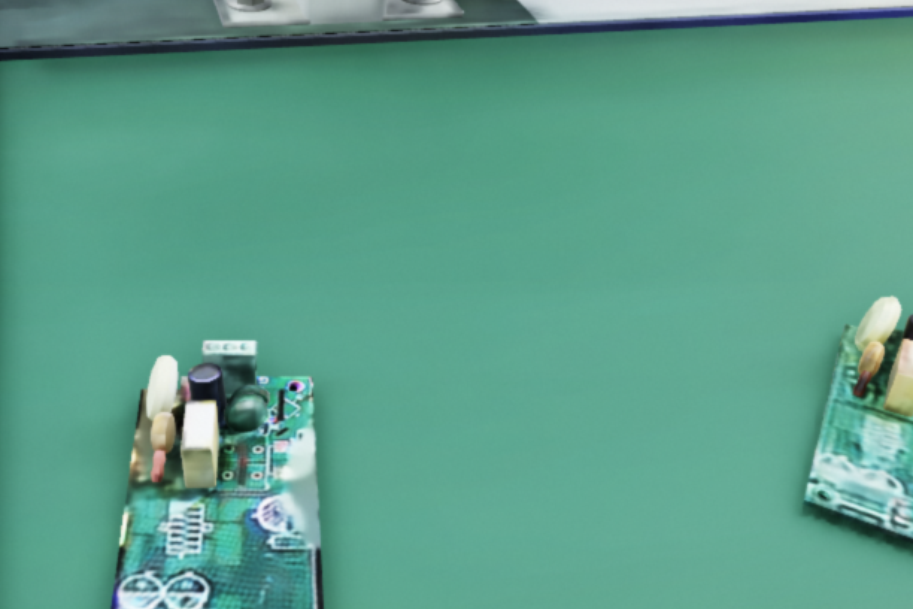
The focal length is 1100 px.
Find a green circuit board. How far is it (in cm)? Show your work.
Position in the image: (239, 520)
Opposite edges: (125, 498), (317, 498)
Apparent span = 317 - 125 = 192 px
Actual span ≈ 4.6 cm
Distance from the camera = focal length × actual span / apparent span = 1100 × 4.6 / 192 = 26.4 cm
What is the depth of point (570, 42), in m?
0.499
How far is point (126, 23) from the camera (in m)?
0.483
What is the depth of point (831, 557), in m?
0.261
